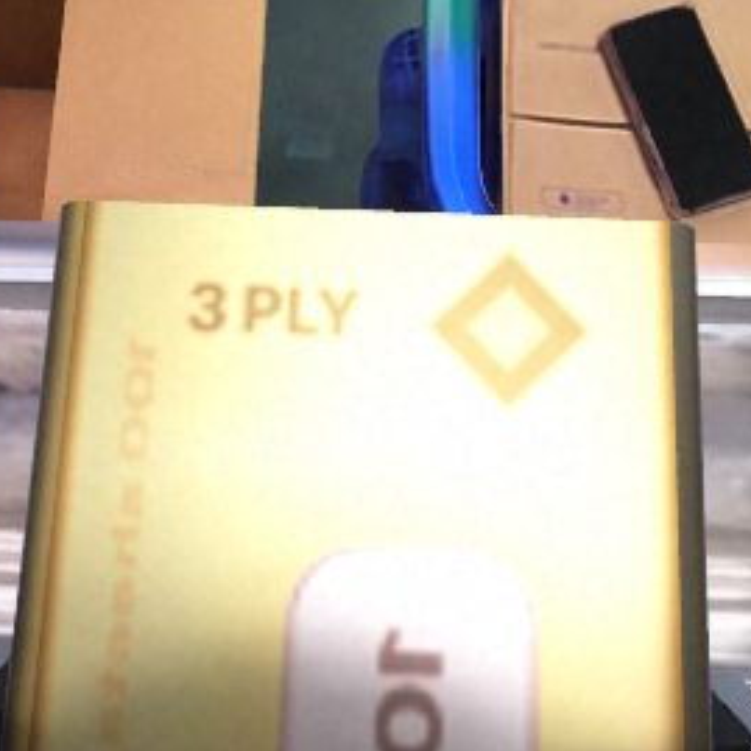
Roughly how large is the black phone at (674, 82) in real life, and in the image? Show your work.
Real size ~ 16.6 cm
Edges: (646, 13), (725, 206)
Apparent size = sqrt((725 - 646)**2 + (206 - 13)**2) = 209 px
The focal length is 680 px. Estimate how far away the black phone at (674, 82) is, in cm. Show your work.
Distance from the camera = focal length * real size / apparent size = 680 * 16.6 / 209 = 54.0 cm
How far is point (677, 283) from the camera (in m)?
0.070
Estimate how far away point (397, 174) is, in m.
0.822
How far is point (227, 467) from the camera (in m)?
0.068
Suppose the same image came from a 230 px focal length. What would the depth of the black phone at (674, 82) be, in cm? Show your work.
Distance from the camera = focal length * real size / apparent size = 230 * 16.6 / 209 = 18.3 cm
